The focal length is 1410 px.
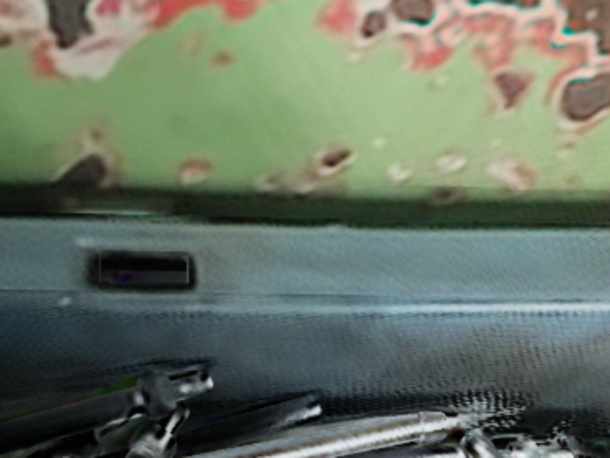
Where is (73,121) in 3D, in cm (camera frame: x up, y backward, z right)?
(2.0, -25.8, -4.3)

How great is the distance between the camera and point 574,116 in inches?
10.54

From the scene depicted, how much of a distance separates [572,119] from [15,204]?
10.8cm

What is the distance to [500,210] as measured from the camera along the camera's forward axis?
0.289m

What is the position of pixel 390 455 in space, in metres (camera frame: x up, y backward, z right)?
(-0.048, -0.300, 0.018)

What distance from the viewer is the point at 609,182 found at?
0.284m

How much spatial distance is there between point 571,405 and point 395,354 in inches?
1.92

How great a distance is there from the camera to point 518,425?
313 millimetres

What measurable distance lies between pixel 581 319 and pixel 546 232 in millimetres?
18

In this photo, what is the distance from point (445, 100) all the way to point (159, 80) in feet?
0.173

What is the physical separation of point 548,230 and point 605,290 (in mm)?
16

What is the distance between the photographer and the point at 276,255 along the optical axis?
0.855 feet

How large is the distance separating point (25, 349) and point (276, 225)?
0.054 metres

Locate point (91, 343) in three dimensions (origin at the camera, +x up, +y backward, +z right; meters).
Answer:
(-0.022, -0.268, -0.041)

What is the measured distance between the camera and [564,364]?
11.39 inches

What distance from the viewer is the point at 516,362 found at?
0.942 feet

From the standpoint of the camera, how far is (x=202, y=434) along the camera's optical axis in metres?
0.285

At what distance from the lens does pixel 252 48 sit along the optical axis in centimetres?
24.7
